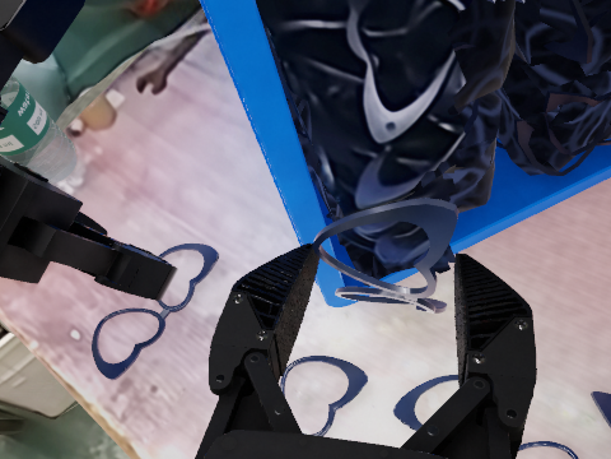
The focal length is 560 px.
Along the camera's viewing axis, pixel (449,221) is 9 in out.
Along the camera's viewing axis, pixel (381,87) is 11 in out.
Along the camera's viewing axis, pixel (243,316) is 9 in out.
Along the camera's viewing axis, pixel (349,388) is 17 in out.
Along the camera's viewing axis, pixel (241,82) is 10 in out.
